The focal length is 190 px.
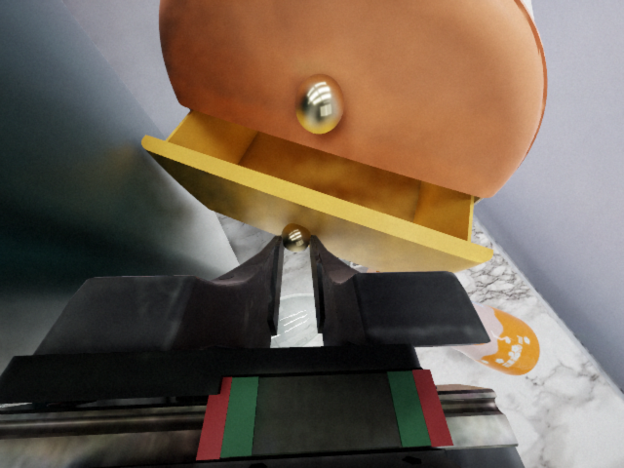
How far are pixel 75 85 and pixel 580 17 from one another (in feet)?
1.350

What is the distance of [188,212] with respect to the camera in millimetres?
157

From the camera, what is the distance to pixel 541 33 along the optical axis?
0.207 m

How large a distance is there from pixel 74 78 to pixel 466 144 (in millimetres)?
187

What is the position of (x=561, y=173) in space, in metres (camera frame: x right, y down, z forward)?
(0.317, -0.078, 0.238)

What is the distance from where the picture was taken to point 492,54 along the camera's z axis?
60 millimetres

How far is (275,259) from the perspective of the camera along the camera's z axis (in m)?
0.116

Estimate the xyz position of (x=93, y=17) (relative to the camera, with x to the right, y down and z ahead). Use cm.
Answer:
(-22.7, -22.5, 19.4)

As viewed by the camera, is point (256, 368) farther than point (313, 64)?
No

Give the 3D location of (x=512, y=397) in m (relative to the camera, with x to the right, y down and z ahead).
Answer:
(0.242, 0.198, 0.226)

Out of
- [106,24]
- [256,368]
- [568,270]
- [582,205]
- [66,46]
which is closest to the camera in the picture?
[256,368]

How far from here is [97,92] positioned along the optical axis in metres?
0.105

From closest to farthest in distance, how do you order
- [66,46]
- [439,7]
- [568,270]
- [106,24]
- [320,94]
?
[439,7] → [320,94] → [66,46] → [106,24] → [568,270]

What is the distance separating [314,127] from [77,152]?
8.9 centimetres

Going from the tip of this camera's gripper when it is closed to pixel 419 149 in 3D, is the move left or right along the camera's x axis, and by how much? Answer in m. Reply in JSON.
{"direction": "right", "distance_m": 0.068}

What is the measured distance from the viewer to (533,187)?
26.7 cm

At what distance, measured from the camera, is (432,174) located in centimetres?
10.8

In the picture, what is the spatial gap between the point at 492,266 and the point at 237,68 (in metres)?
0.384

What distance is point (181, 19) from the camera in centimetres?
8.2

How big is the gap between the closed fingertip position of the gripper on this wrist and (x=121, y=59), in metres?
0.318

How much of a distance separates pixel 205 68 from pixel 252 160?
114mm

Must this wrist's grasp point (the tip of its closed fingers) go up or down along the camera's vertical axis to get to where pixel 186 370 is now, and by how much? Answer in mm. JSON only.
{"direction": "down", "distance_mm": 18}

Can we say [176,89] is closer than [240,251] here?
Yes

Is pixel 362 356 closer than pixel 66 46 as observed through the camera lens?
Yes

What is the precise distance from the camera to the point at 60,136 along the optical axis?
0.206ft

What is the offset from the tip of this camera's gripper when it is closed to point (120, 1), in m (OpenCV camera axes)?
(-0.186, -0.241, 0.053)
